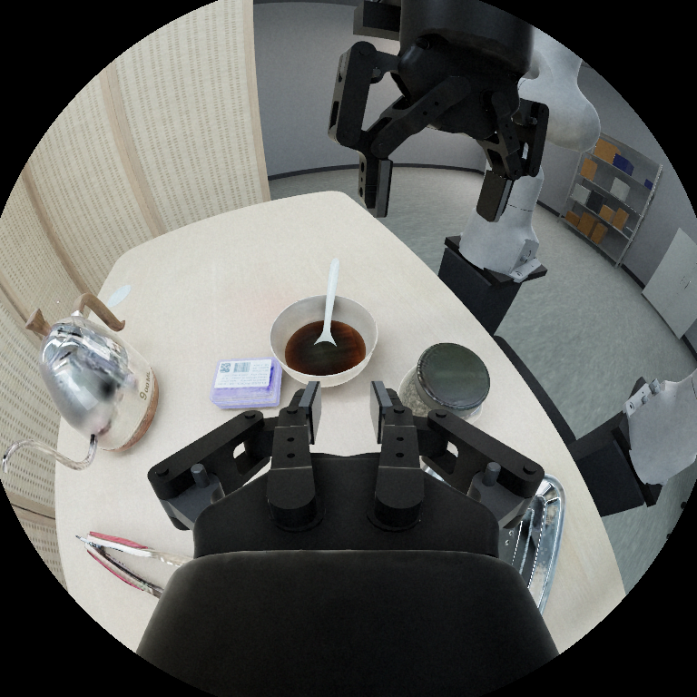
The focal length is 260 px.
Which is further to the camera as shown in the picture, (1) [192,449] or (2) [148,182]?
(2) [148,182]

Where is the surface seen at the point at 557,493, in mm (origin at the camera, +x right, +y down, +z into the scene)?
(234, 162, 186)

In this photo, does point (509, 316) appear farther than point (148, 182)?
Yes

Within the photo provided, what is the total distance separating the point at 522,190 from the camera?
11.86 inches

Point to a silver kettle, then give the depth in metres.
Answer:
(83, 374), 0.158 metres

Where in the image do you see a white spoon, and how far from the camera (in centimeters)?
[335,267], 31.0 centimeters

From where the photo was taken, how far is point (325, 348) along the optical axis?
0.995ft

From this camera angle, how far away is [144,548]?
0.148 meters

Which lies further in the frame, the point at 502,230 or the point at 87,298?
the point at 502,230

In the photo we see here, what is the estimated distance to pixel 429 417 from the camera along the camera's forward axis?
0.342 feet

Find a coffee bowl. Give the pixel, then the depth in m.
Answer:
(338, 367), 0.287 m

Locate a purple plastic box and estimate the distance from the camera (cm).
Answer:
(240, 374), 27.0 cm

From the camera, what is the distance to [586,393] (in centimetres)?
102.3

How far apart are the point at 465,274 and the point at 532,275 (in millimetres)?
160

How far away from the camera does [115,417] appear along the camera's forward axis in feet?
0.637

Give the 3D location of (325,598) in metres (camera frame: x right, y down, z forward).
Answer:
(-0.002, 0.025, 0.017)

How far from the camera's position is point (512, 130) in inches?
3.55

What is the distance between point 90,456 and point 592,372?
2.067 metres

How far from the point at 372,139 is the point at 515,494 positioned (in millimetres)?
164

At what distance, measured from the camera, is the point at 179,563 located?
0.450 feet

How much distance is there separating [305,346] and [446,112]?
270 millimetres
